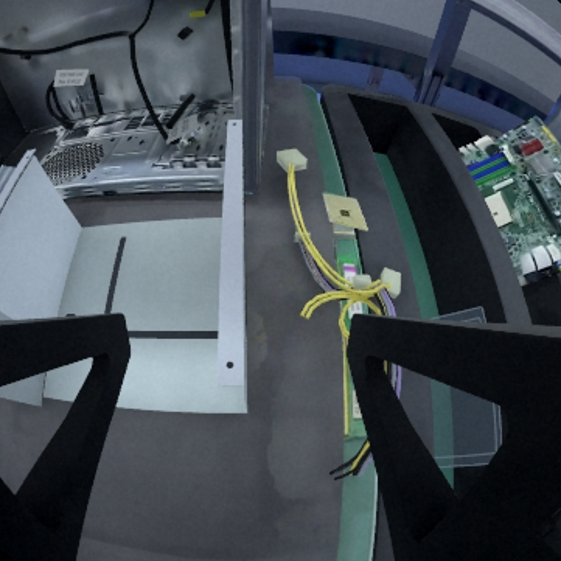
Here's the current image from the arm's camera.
Operator: How far must I translate sideways so my jaws align with the tan cpu chip at (351, 215) in inches? No need to be exact.
Robot: right by 3 inches
Operator: Which direction and how far sideways to align the fingertips with the silver metal power supply case at (55, 257) in inches? No need to be exact.
Robot: left by 5 inches
Operator: does point (212, 50) fall within 9 inches of gripper tips
Robot: nope
Operator: How far ahead of your fingertips is the tan cpu chip at (351, 215), counting only the way the gripper faces in inches? No need to be exact.
Robot: 6 inches
Operator: to get to point (364, 219), which way does the gripper go and how far on each axis
I need it in inches. No need to be exact.
Robot: right by 4 inches, up by 1 inch, forward by 6 inches
Operator: Along the gripper's pointing direction, would the silver metal power supply case at (55, 257) lie beyond a 6 inches advance?
Robot: nope
